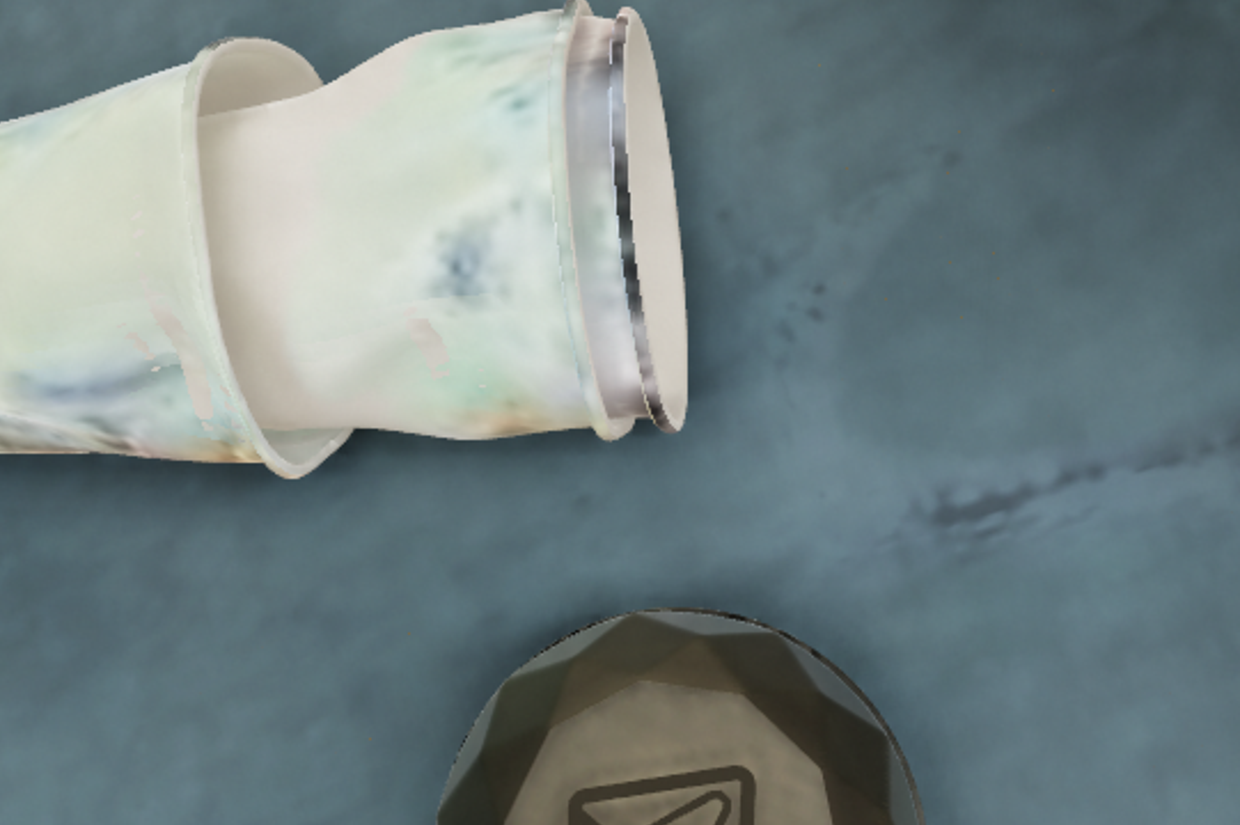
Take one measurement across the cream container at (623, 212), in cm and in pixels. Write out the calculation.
Real size ≈ 6.7 cm
Endpoints: (604, 18), (644, 416)
Apparent size = √((644 − 604)² + (416 − 18)²) = 400 px
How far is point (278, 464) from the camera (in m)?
0.266
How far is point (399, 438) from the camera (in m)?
0.314
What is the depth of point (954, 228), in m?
0.316
